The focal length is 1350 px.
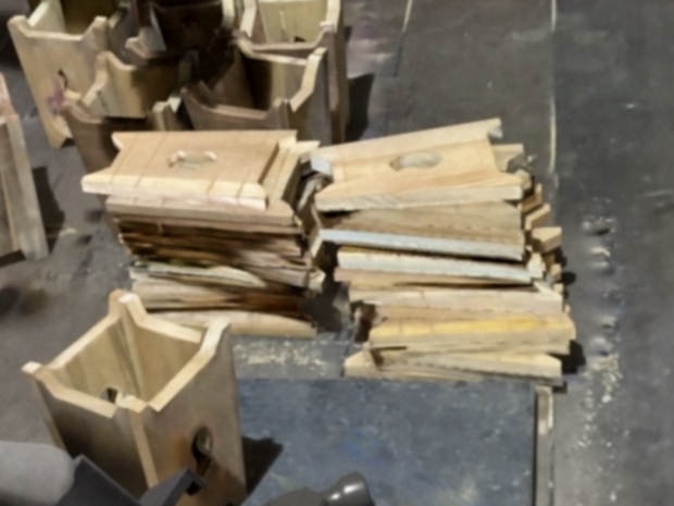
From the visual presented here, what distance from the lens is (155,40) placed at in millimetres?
1341

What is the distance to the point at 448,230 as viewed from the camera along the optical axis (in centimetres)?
103.6

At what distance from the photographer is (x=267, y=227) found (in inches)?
41.70

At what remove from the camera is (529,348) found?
106.0 centimetres

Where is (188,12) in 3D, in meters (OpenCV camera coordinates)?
(-0.149, -0.242, 1.349)

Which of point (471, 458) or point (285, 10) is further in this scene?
point (285, 10)

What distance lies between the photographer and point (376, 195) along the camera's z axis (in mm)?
1035

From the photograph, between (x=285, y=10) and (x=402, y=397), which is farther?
(x=285, y=10)

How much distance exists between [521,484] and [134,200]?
371 millimetres

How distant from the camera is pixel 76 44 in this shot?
1.33 m

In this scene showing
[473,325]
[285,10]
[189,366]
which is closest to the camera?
[189,366]

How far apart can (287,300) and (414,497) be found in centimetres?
23.7

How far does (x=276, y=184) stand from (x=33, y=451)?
44.6cm

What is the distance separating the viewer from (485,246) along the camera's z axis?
1.03 m

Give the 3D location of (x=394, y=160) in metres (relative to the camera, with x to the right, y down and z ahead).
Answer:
(0.045, -0.073, 1.072)

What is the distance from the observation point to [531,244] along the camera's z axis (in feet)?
3.57

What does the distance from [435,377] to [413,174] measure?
0.16 m
